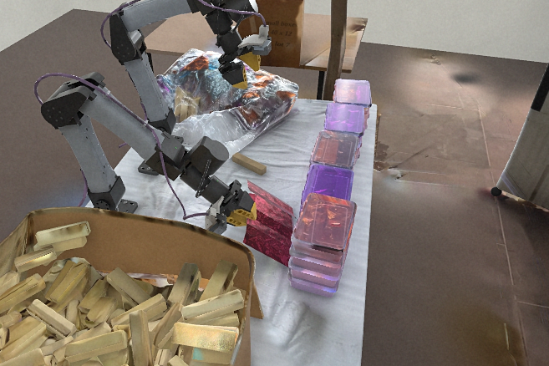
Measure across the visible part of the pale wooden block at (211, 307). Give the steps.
True size ≈ 11.3 cm
Endpoints: (183, 317), (243, 297)
Apparent size = √((243 - 183)² + (317 - 297)²) = 63 px
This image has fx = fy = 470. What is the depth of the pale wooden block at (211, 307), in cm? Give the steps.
Depth = focal length · true size / apparent size = 470 · 11.3 / 63 = 84.3 cm
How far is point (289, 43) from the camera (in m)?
1.995
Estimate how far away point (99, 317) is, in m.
0.938
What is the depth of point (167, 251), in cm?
103.3
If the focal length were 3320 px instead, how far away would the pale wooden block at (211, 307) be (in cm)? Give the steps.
Depth = focal length · true size / apparent size = 3320 · 11.3 / 63 = 595.5 cm
